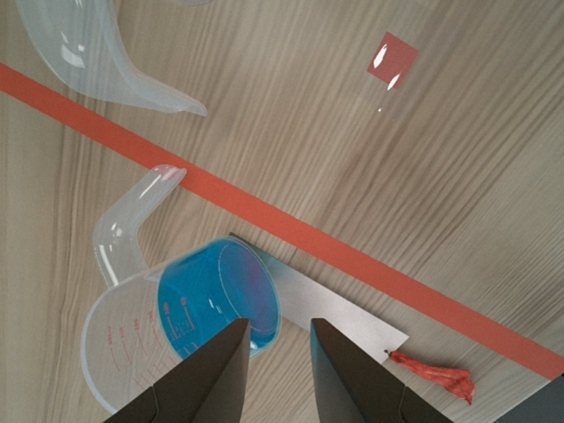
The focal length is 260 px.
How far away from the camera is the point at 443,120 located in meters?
0.142

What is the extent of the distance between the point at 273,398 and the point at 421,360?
5.48 inches

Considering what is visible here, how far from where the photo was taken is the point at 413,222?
0.536ft

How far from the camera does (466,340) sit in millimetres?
183

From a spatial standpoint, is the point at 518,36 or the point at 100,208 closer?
the point at 518,36

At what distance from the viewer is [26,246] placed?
0.806 feet

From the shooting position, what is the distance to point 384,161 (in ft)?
0.509

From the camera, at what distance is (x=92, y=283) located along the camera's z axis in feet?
0.801

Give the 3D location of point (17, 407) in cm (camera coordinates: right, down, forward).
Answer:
(-36.8, 27.4, 36.1)

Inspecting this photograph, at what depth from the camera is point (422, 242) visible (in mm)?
166

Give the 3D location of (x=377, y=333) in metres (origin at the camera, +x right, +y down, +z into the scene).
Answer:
(0.071, 0.091, 0.192)

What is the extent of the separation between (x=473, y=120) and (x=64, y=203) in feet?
0.983

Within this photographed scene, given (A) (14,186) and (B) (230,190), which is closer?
(B) (230,190)

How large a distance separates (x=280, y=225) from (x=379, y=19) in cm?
13.0

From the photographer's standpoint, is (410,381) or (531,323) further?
(410,381)

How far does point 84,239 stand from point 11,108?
113mm

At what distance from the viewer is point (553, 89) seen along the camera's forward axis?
5.03 inches
